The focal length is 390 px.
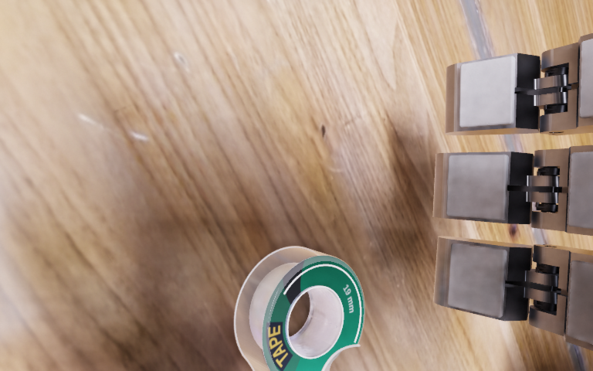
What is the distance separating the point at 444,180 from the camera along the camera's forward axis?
0.563 ft

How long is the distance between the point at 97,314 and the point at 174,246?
3.5 cm

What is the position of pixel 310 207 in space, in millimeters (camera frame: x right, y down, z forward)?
(7, 11, 193)

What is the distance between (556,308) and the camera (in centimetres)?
14.9

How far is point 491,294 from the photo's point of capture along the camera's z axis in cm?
15.3

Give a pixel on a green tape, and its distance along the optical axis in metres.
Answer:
(331, 293), 0.173 metres

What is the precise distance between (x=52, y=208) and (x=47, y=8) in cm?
6.7

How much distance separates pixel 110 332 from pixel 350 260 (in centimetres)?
11.6

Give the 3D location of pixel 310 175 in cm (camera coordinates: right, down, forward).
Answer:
(0.7, -0.5, 19.3)

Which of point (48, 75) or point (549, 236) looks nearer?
point (48, 75)

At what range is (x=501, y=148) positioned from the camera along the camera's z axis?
29.4 centimetres

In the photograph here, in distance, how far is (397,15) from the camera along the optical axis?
231 millimetres

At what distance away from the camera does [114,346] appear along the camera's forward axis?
14.2 cm

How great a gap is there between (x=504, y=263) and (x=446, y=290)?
0.087ft

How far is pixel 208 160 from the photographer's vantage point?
0.536 ft

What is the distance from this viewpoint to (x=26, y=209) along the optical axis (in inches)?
5.04

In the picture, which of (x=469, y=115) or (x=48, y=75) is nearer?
(x=48, y=75)

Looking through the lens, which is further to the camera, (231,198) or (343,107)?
(343,107)
